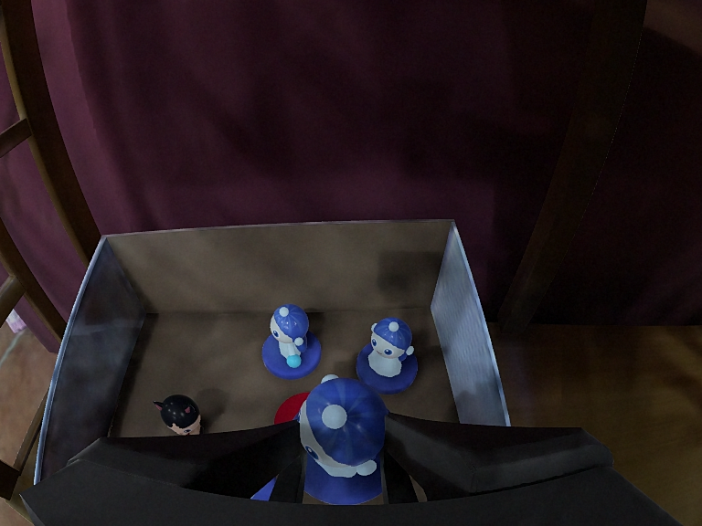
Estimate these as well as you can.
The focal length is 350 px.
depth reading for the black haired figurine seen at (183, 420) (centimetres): 18
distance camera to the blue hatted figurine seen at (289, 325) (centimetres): 22
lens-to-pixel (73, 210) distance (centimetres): 23
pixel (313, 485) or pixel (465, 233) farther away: pixel (465, 233)
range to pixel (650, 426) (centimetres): 19
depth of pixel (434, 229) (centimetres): 24
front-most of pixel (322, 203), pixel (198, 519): pixel (198, 519)
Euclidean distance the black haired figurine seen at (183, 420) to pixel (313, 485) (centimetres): 11
